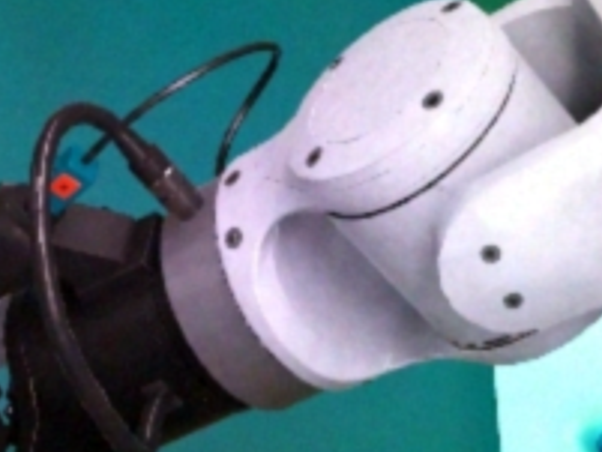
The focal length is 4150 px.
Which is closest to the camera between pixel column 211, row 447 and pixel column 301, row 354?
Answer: pixel column 301, row 354
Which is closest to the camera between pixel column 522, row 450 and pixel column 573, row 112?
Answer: pixel column 573, row 112
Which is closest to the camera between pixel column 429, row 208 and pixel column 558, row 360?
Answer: pixel column 429, row 208
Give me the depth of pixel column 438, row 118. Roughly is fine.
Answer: 1.2 m
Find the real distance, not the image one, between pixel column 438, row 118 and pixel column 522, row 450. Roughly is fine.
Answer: 0.8 m
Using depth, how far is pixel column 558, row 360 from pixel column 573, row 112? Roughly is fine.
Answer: 0.8 m
